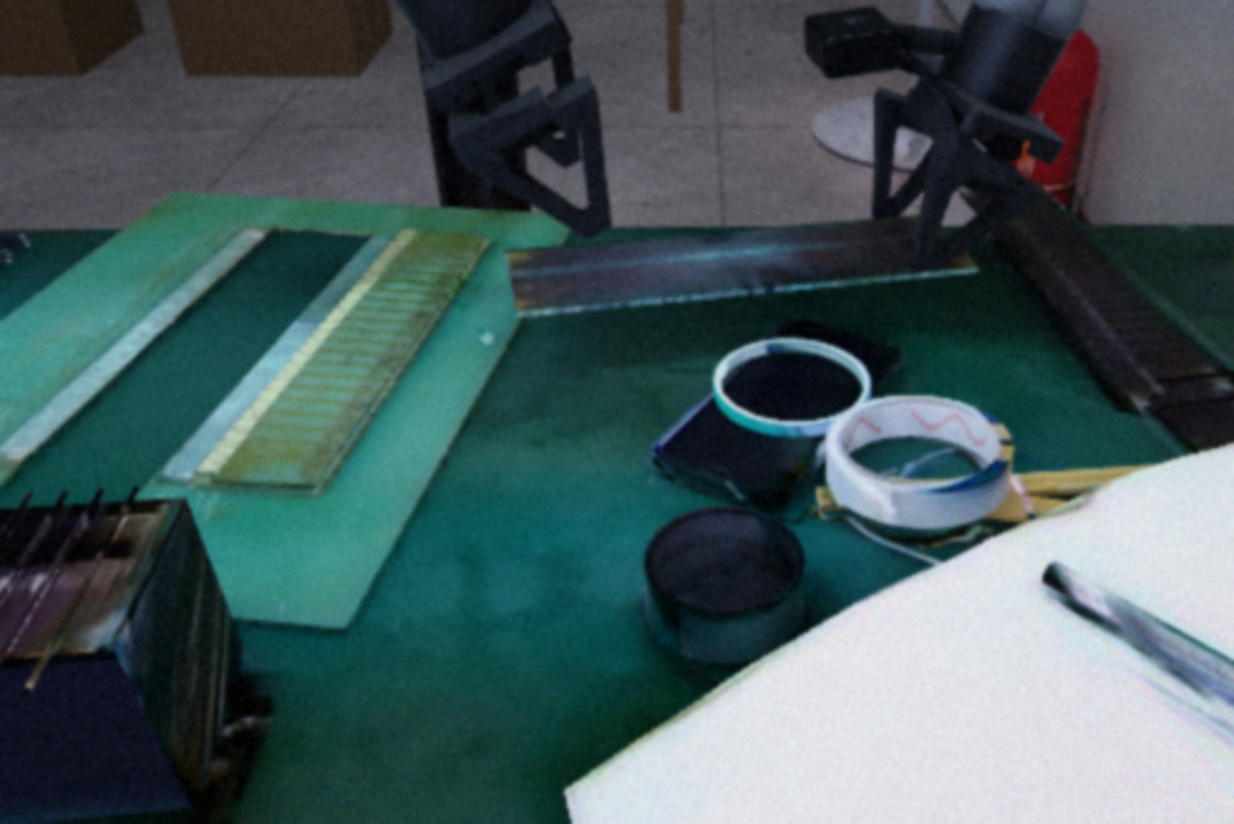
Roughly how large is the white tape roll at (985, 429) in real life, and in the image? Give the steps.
True size ≈ 8.5 cm
Opposite edges: (826, 462), (1011, 462)
Apparent size = 1011 − 826 = 185 px
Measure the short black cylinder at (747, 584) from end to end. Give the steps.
True size ≈ 6.3 cm
Opposite edges: (644, 584), (803, 584)
Apparent size = 803 − 644 = 159 px
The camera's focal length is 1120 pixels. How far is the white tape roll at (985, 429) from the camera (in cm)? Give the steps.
Depth = focal length × true size ÷ apparent size = 1120 × 8.5 ÷ 185 = 51.5 cm
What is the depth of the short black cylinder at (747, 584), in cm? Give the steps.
Depth = focal length × true size ÷ apparent size = 1120 × 6.3 ÷ 159 = 44.4 cm
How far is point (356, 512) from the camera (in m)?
0.514
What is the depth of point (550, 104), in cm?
49.8
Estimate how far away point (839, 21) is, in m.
0.586
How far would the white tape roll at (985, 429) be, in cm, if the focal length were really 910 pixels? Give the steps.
Depth = focal length × true size ÷ apparent size = 910 × 8.5 ÷ 185 = 41.8 cm
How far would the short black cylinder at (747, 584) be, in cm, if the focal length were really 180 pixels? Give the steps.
Depth = focal length × true size ÷ apparent size = 180 × 6.3 ÷ 159 = 7.1 cm
